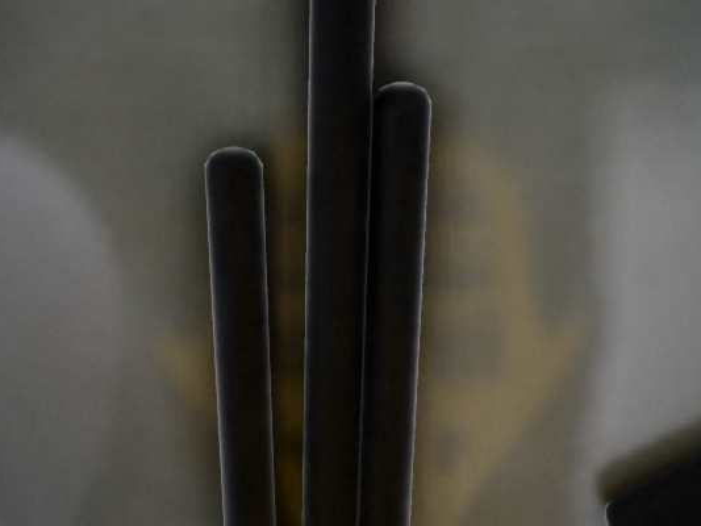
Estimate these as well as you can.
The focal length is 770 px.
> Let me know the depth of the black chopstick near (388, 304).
6.4 cm
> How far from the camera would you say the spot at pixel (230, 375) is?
6.6 cm
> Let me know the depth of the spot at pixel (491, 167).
6.3 cm
